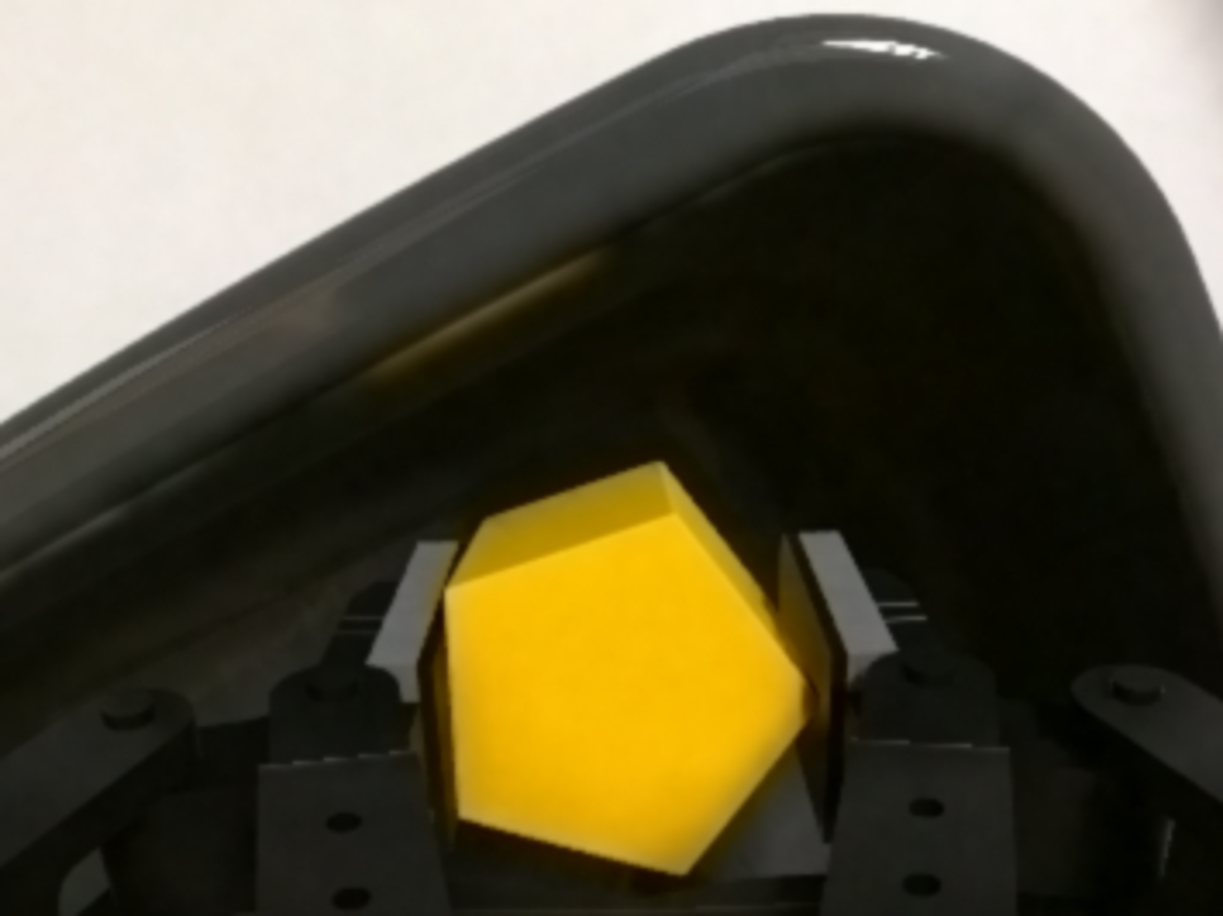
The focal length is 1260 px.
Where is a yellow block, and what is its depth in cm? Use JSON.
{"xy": [614, 659], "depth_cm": 12.4}
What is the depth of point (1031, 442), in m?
0.143
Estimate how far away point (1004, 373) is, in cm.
14.1
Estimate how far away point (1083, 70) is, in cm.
11.1
